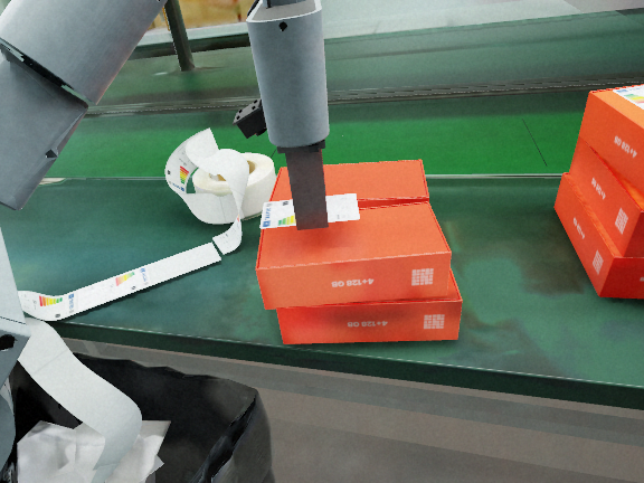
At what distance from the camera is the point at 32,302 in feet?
1.708

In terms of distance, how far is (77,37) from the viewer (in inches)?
7.30

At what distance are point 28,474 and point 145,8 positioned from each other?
0.677 m

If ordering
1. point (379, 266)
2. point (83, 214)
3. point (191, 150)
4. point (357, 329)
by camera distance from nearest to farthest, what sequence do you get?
1. point (379, 266)
2. point (357, 329)
3. point (191, 150)
4. point (83, 214)

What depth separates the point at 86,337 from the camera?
53.1 centimetres

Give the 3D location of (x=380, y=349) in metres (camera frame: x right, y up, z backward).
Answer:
(0.060, -0.112, -0.452)

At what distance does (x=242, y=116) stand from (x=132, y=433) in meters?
0.460

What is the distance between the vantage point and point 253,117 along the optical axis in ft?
1.170

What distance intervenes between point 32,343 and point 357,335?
0.388 m

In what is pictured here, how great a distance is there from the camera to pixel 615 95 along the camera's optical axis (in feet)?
1.651

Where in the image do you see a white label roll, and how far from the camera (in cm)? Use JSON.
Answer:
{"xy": [240, 190], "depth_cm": 62.7}

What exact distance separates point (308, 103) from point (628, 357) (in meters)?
0.380

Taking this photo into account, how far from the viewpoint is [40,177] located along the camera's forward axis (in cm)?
20.7

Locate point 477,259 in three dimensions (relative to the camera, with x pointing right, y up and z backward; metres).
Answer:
(0.194, -0.023, -0.556)

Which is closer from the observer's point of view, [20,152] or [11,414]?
[11,414]

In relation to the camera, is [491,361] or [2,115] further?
[491,361]

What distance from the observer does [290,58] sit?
0.267 meters

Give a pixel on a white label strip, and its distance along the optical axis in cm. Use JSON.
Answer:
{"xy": [96, 406], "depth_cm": 52.0}

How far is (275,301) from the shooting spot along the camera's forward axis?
429mm
